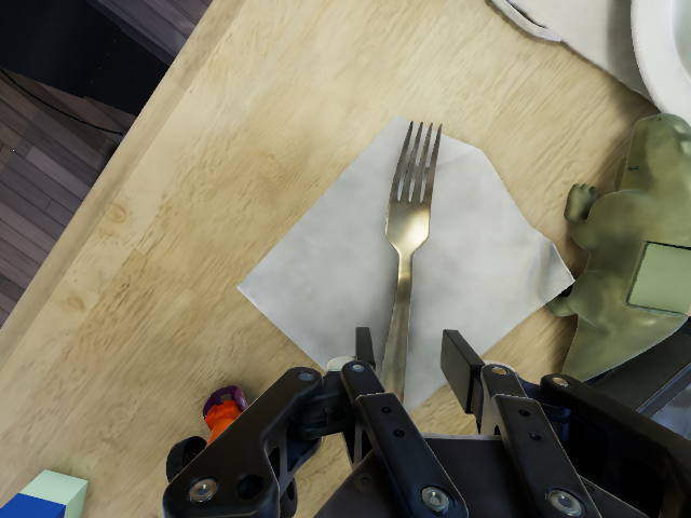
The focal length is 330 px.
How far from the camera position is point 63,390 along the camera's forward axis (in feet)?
0.73

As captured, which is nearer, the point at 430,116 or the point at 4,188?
the point at 430,116

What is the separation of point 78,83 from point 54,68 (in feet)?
0.12

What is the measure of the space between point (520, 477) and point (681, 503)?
0.119ft

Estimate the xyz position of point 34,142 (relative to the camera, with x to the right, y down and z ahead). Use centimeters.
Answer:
(-101.8, -37.9, 106.4)

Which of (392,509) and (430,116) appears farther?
(430,116)

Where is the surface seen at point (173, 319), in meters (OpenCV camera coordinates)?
(-0.113, 0.040, 0.214)

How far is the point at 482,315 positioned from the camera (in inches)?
8.30

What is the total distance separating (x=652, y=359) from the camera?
0.18 meters

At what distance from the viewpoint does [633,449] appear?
89 mm

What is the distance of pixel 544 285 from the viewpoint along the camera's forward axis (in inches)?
8.02

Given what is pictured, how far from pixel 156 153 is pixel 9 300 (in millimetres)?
1473

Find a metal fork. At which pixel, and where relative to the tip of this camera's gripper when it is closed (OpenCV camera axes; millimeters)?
[412,221], offset (11, -67, 34)

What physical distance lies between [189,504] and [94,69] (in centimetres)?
53.7

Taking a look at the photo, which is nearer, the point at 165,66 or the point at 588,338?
the point at 588,338

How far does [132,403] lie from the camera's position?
8.88 inches

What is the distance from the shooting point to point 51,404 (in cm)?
22.6

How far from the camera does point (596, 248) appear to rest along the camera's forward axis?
0.18m
